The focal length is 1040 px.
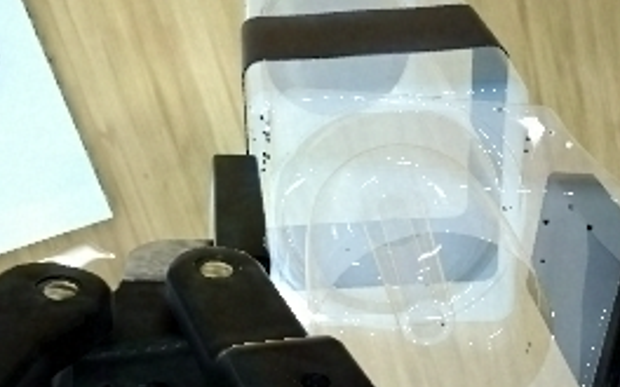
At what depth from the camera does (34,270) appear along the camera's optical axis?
0.386 feet

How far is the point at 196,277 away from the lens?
119 millimetres

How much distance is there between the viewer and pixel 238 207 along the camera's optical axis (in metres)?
0.145

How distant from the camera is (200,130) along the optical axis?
0.352 m

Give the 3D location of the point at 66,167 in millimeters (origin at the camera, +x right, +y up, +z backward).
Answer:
(-83, 9, -347)

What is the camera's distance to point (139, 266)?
0.133 meters

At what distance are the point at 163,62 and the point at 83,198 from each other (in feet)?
0.182

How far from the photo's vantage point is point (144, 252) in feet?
0.447

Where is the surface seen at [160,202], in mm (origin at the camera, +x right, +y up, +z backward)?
(-52, -3, -361)

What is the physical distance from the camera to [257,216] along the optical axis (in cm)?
14.3

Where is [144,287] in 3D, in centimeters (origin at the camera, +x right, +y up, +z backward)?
(-2.1, -1.2, -12.8)

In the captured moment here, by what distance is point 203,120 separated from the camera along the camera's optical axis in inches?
13.80

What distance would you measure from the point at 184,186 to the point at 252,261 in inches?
9.41

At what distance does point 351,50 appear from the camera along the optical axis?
18.0cm
